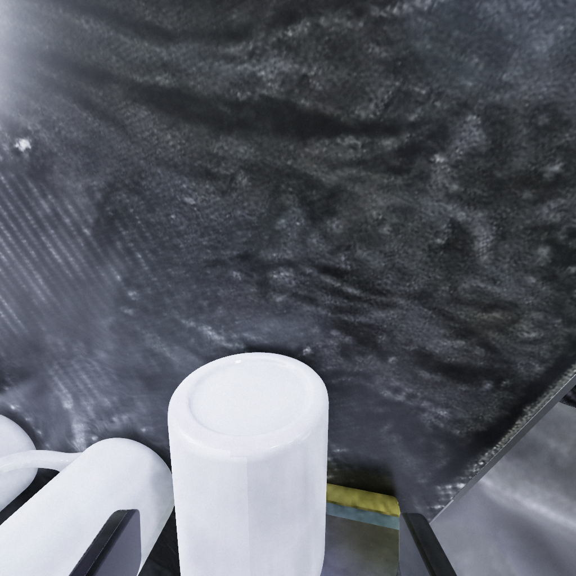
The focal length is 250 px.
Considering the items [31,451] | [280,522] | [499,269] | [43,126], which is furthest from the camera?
[31,451]

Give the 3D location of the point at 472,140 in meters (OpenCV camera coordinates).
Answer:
(0.074, -0.059, 0.101)

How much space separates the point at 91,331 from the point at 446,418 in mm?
215

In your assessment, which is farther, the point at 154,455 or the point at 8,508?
the point at 8,508

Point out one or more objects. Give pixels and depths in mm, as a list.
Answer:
- white mug [217, 419]: 94 mm

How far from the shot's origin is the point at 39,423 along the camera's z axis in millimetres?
195

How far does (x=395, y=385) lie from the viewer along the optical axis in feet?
0.440

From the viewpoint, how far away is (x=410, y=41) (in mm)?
97

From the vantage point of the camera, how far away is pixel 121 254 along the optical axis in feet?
0.471

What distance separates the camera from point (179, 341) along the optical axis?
0.497 feet

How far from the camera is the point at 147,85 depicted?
0.118m

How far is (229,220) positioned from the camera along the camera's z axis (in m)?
0.127

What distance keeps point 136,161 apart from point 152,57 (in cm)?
4.5

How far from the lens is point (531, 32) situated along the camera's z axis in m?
0.090

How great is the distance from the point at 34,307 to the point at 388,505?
0.823 ft

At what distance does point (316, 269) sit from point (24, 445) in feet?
0.841

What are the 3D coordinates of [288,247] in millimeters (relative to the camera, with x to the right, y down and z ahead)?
(0, -20, 125)

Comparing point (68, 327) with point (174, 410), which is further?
point (68, 327)
